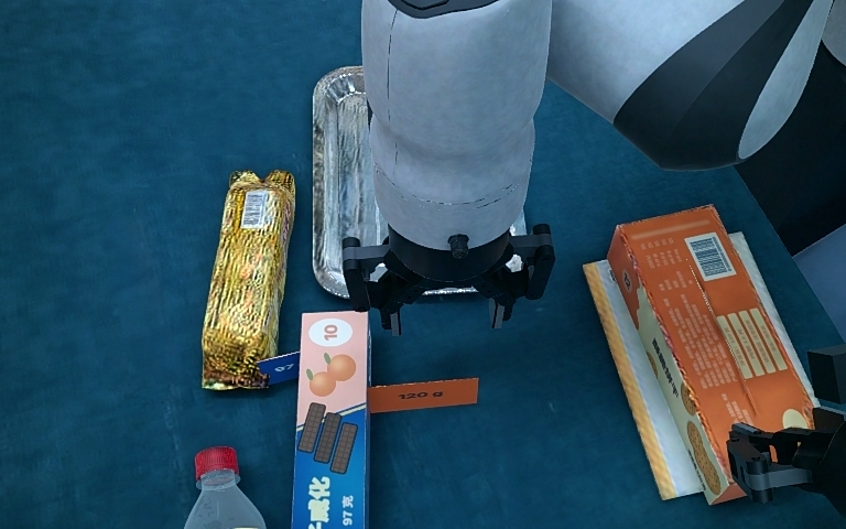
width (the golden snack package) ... 6.0 cm.
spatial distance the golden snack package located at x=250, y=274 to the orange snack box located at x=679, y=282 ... 34.2 cm.
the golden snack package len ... 18.3 cm.
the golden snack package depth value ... 72.1 cm.
